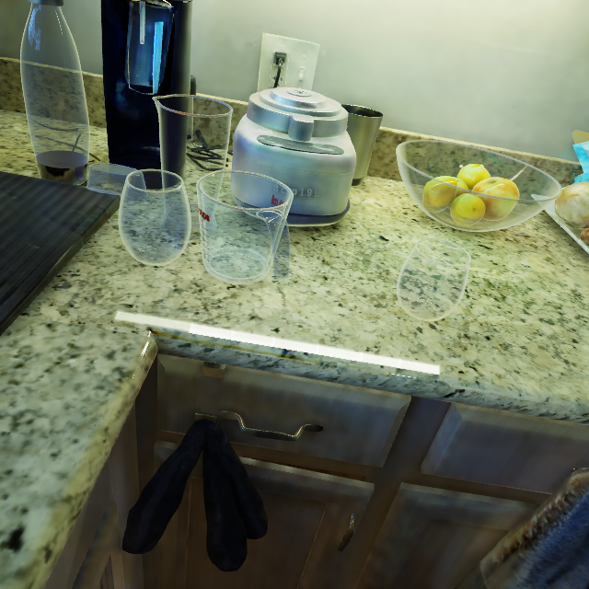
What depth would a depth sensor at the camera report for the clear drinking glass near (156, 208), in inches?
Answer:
21.9 in
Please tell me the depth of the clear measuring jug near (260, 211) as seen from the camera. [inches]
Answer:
21.2 in
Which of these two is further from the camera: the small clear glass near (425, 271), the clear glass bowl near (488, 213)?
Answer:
The clear glass bowl
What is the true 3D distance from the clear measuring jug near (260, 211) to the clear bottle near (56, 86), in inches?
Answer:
15.1 in
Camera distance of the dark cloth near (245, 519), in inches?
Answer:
25.2 in
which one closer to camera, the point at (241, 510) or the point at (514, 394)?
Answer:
The point at (514, 394)
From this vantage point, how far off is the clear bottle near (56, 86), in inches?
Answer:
26.5 in
